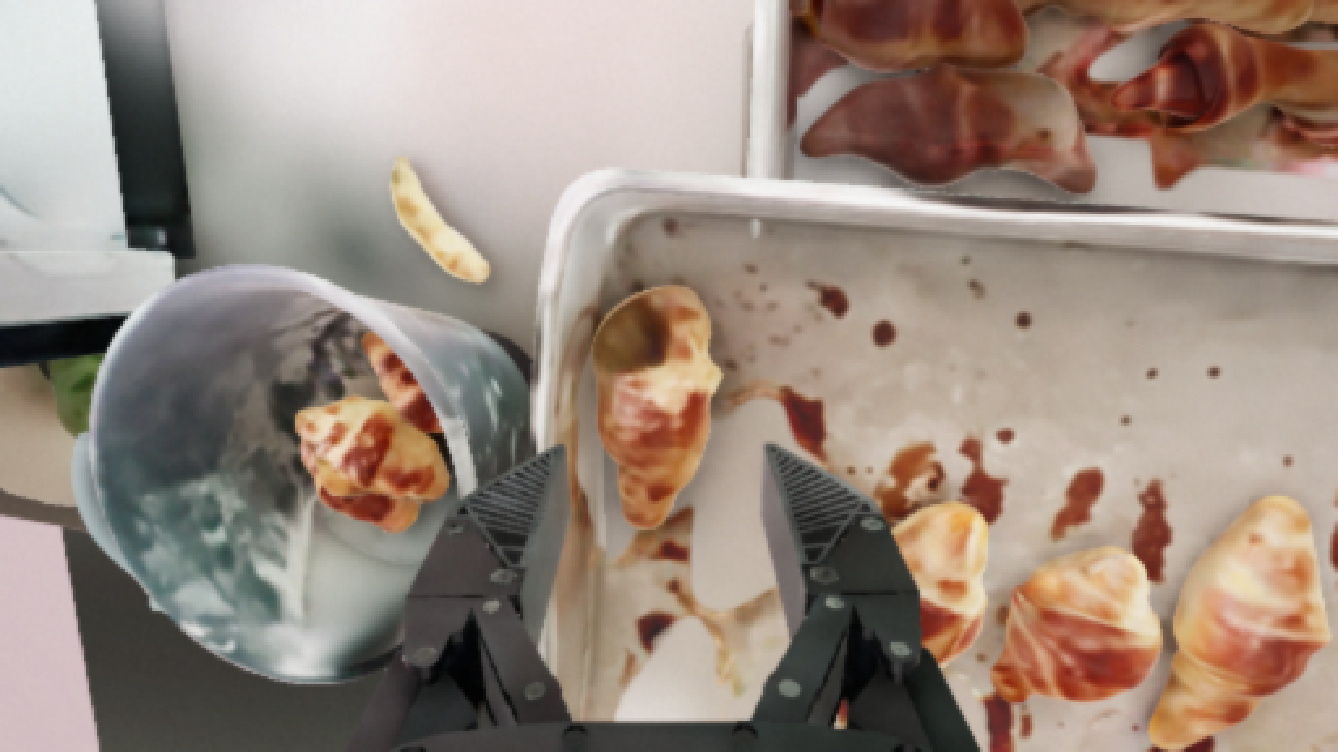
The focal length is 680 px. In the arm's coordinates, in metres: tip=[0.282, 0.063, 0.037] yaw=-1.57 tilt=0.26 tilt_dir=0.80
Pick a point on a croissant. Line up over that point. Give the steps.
Croissant: pixel (662, 332)
Spot straight below the gripper: (679, 447)
Gap right in the picture ≈ -0.007 m
Gap up in the picture ≈ 0.042 m
Picture right, in the arm's axes = (cos(yaw), sin(yaw)) = (cos(-1.57), sin(-1.57)) = (0.001, -1.000)
Picture up, in the arm's axes = (-sin(yaw), cos(yaw)) = (1.000, 0.001)
Move = gap right × picture right + gap up × picture up = -0.007 × (0.001, -1.000) + 0.042 × (1.000, 0.001) = (0.042, 0.007) m
Target = tip + move = (0.282, 0.063) + (0.042, 0.007) = (0.324, 0.070) m
Distance to move = √(0.042² + 0.007²) = 0.043 m
Lined up already (within 0.02 m)? 0.043 ≥ 0.02, so no
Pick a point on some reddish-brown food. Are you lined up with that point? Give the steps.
Reddish-brown food: pixel (994, 113)
Spot straight below the gripper: (679, 447)
Gap right in the picture ≈ 0.115 m
Gap up in the picture ≈ 0.124 m
Picture right, in the arm's axes = (cos(yaw), sin(yaw)) = (cos(-1.57), sin(-1.57)) = (0.001, -1.000)
Picture up, in the arm's axes = (-sin(yaw), cos(yaw)) = (1.000, 0.001)
Move = gap right × picture right + gap up × picture up = 0.115 × (0.001, -1.000) + 0.124 × (1.000, 0.001) = (0.124, -0.115) m
Target = tip + move = (0.282, 0.063) + (0.124, -0.115) = (0.406, -0.052) m
Distance to move = √(0.124² + (-0.115)²) = 0.169 m
Lined up (within 0.02 m)? 0.169 ≥ 0.02, so no
